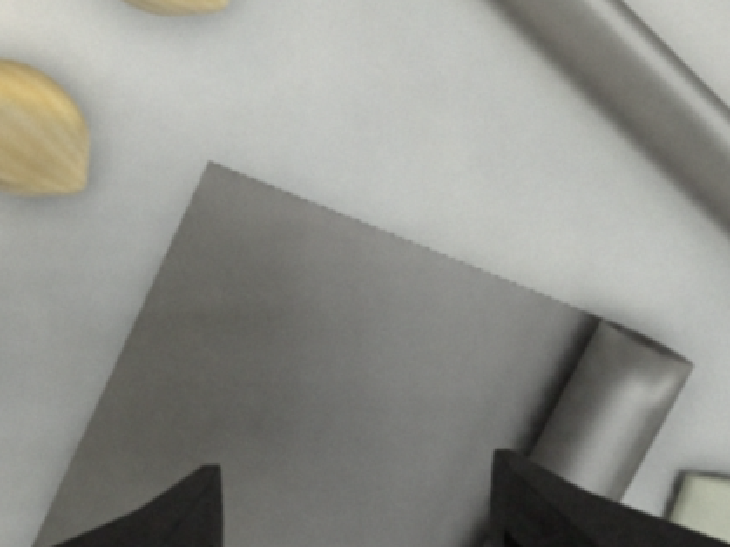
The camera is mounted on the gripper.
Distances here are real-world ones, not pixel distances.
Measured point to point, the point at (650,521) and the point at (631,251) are 167 mm apart.
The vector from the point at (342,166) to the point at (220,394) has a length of 64 mm.
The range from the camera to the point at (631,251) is 296 mm.
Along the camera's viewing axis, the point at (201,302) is 286 mm out.
